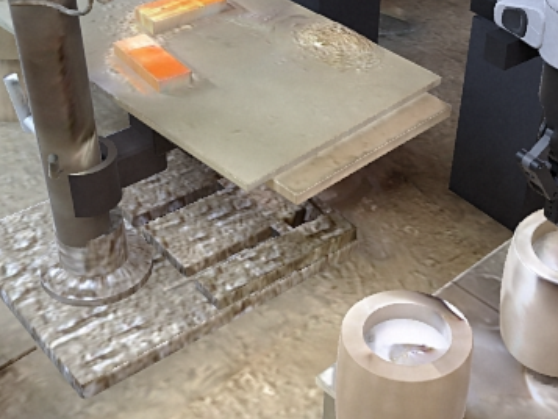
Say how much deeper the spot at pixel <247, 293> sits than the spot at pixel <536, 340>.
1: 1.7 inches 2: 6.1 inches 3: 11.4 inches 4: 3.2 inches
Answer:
3
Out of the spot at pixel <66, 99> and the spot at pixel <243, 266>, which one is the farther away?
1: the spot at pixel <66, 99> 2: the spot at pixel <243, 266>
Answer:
2
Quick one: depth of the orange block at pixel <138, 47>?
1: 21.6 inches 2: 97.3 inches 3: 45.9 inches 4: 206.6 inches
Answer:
3
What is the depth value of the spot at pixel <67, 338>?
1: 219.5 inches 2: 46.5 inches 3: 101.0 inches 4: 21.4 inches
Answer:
2
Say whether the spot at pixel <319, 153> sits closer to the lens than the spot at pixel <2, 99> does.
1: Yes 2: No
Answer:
1
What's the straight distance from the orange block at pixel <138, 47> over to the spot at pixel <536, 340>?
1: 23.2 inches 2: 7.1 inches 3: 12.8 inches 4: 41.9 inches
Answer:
1
